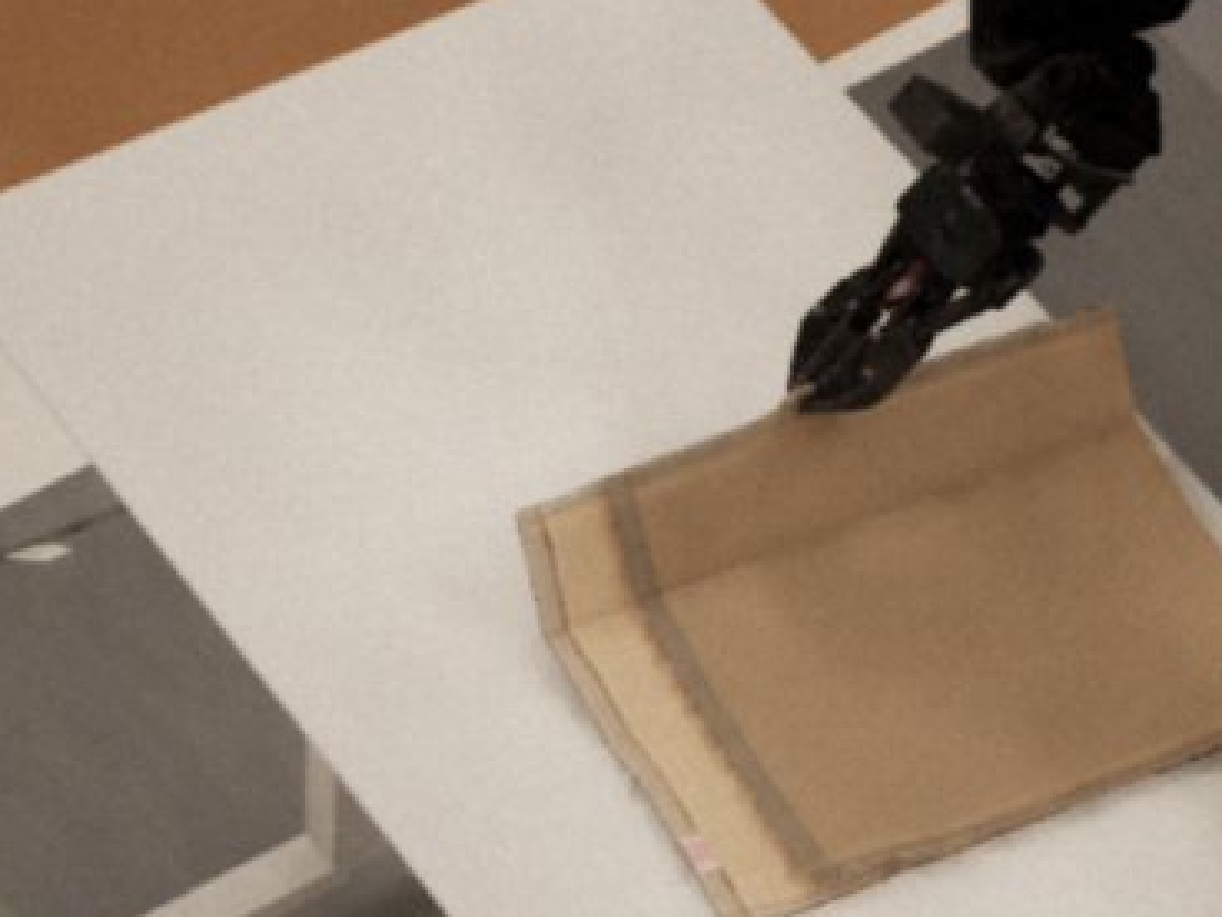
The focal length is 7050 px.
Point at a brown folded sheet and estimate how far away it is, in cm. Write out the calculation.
Pixel: (748, 619)
Endpoints: (598, 727), (1187, 501)
Span in the image = sqrt((1187 - 598)**2 + (727 - 501)**2) = 631 px
Real span ~ 41.4 cm
Distance from the camera = focal length * real span / span in the image = 7050 * 41.4 / 631 = 462.6 cm
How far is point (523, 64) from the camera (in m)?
4.707
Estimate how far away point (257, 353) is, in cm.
451.7
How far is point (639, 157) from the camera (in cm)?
465.4
